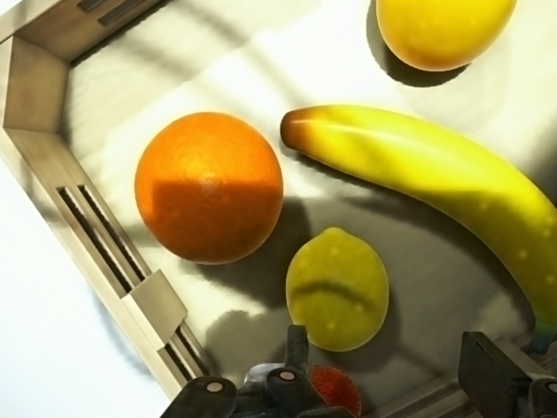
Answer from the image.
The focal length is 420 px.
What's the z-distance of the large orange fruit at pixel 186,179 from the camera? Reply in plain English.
The large orange fruit at pixel 186,179 appears at a camera distance of 0.171 metres.
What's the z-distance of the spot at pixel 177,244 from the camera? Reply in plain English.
The spot at pixel 177,244 appears at a camera distance of 0.183 metres.
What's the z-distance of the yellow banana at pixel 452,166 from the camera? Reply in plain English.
The yellow banana at pixel 452,166 appears at a camera distance of 0.199 metres.
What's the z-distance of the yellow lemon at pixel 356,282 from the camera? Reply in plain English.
The yellow lemon at pixel 356,282 appears at a camera distance of 0.192 metres.
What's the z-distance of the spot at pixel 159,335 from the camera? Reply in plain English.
The spot at pixel 159,335 appears at a camera distance of 0.200 metres.
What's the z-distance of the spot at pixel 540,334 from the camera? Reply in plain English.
The spot at pixel 540,334 appears at a camera distance of 0.214 metres.
